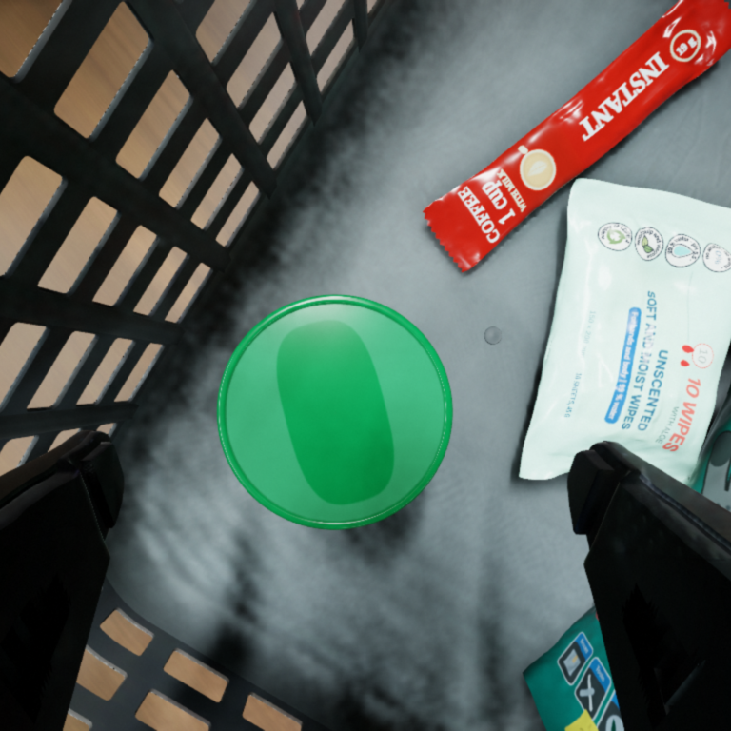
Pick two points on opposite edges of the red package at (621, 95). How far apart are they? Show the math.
Physical size ≈ 15.4 cm
Edges: (440, 244), (728, 8)
Size in the image = √((728 − 440)² + (244 − 8)²) = 372 px
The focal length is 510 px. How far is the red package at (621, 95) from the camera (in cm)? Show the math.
Distance from the camera = focal length × physical size / size in the image = 510 × 15.4 / 372 = 21.1 cm
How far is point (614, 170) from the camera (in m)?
0.23
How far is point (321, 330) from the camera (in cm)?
14.3
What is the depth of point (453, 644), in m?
0.23
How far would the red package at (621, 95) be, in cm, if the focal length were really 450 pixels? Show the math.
Distance from the camera = focal length × physical size / size in the image = 450 × 15.4 / 372 = 18.6 cm
